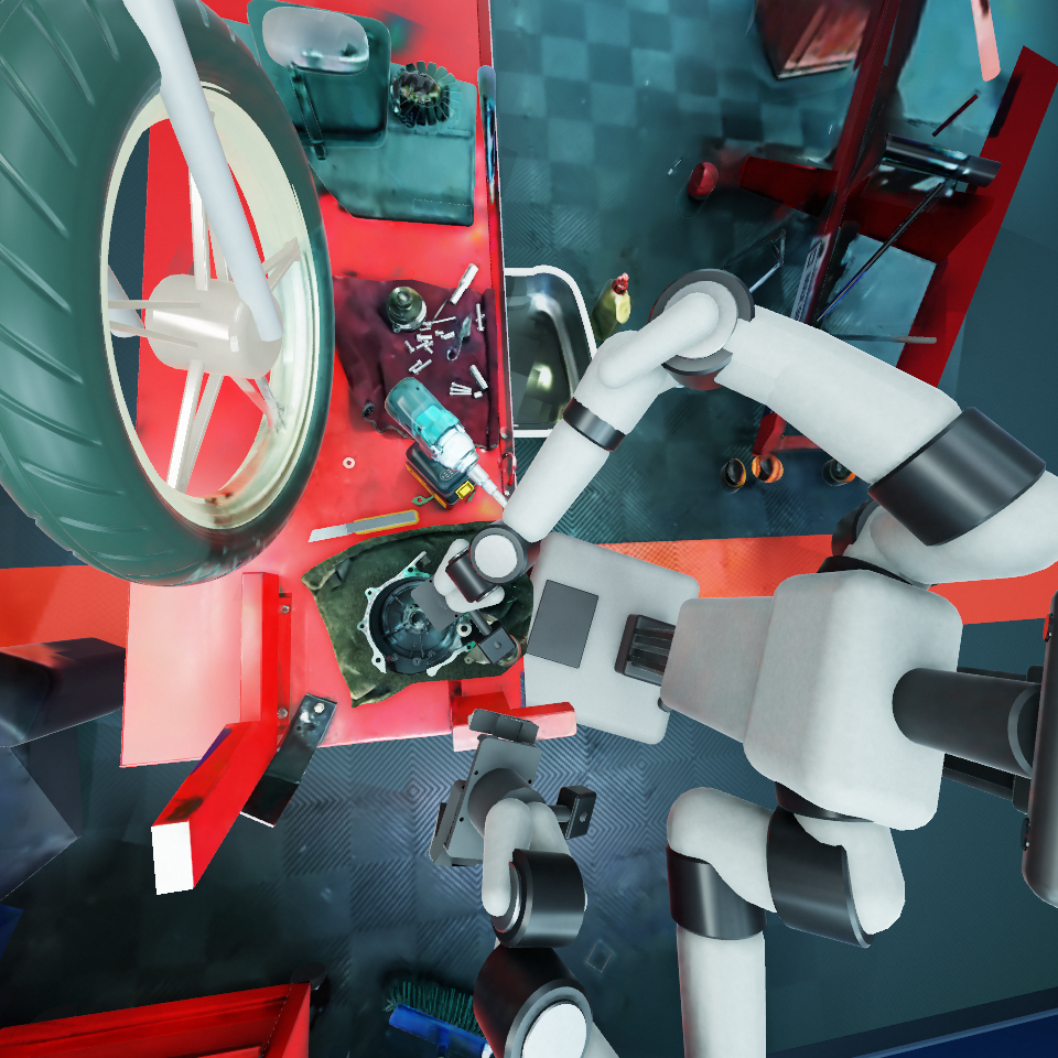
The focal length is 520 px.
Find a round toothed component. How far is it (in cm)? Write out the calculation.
Position in the image: (423, 107)
Edges: (391, 98), (461, 98)
Size in the image = 461 - 391 = 70 px
True size: about 12.8 cm
Depth = focal length * true size / size in the image = 520 * 12.8 / 70 = 95.1 cm
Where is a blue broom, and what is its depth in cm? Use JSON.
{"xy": [431, 1029], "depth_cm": 126.4}
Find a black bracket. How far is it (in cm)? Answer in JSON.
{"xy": [284, 779], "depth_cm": 79.1}
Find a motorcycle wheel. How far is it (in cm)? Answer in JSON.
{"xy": [51, 411], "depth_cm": 35.2}
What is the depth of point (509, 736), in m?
0.502
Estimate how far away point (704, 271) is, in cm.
42.6
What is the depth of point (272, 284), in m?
0.678
